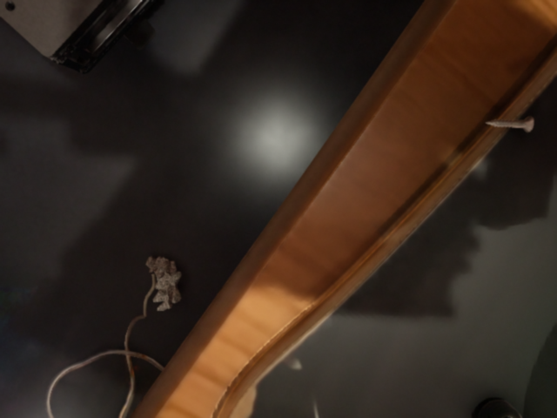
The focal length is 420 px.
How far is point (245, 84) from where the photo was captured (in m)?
0.871

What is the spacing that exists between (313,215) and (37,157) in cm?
84.0

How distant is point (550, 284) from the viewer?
181 mm

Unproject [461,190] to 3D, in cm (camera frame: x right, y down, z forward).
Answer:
(7.3, -0.7, 16.8)

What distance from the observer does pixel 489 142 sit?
0.168 metres

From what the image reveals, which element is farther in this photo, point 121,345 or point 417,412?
point 121,345

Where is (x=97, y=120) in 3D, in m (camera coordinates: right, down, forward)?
(-0.363, -0.177, 0.846)

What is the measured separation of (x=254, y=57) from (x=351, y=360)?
2.582 feet

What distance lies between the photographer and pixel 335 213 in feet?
0.573

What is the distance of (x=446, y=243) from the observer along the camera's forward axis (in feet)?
0.559

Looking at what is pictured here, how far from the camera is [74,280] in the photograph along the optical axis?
2.948 ft

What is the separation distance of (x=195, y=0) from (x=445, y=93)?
30.94 inches

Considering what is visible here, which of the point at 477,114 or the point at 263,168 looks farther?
the point at 263,168

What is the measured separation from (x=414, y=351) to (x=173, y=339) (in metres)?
0.860

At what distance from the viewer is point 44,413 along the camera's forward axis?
0.943 meters

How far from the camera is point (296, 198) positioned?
18.1cm

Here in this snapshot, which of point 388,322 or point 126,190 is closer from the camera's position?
point 388,322
